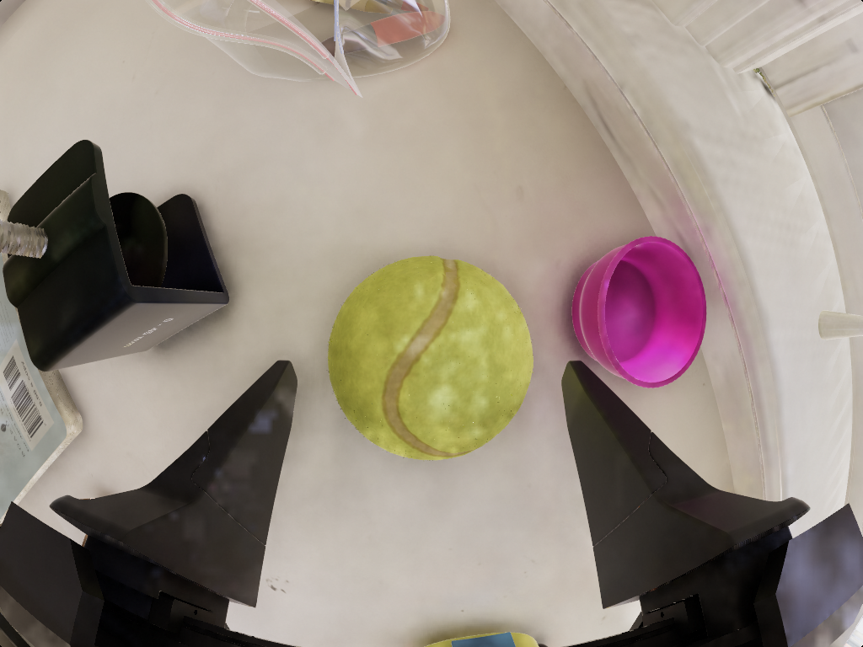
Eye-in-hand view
### What width must the gripper clear to close on the green tennis ball?
5.6cm

### what depth is the black clamp at
6.3cm

### Please tell me whether the magenta cup or the green tennis ball is farther from the camera.
the magenta cup

